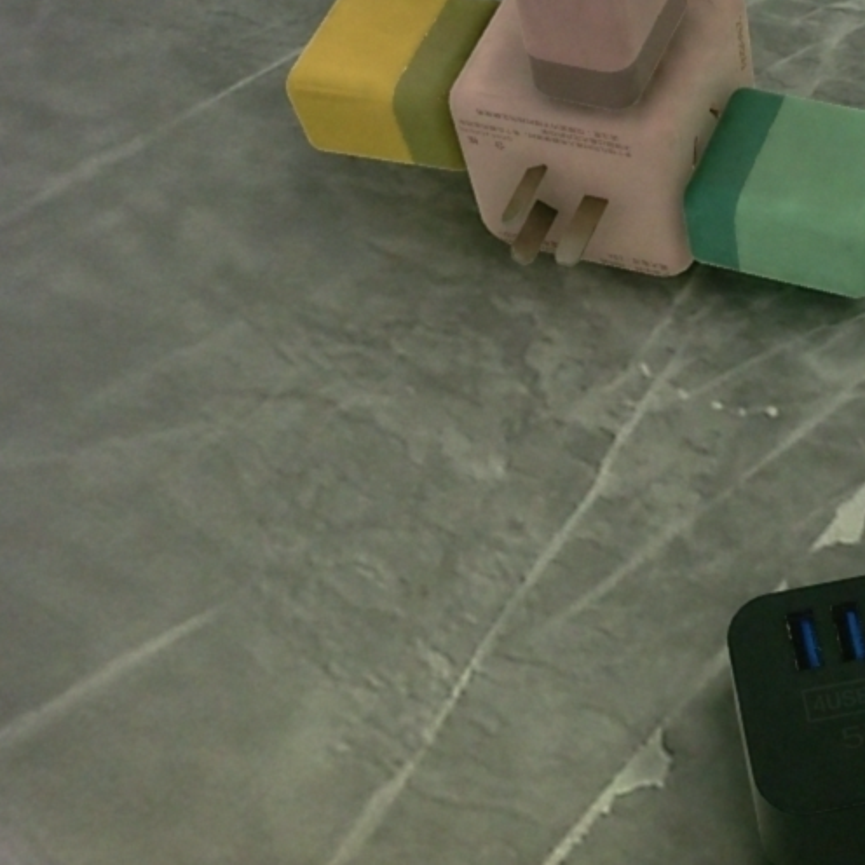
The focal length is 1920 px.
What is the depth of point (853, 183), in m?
0.446
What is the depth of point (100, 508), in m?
0.460
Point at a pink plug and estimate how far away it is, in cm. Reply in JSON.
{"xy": [612, 13], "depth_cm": 41.1}
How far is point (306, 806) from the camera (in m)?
0.407
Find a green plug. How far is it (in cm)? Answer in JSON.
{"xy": [818, 232], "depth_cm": 44.2}
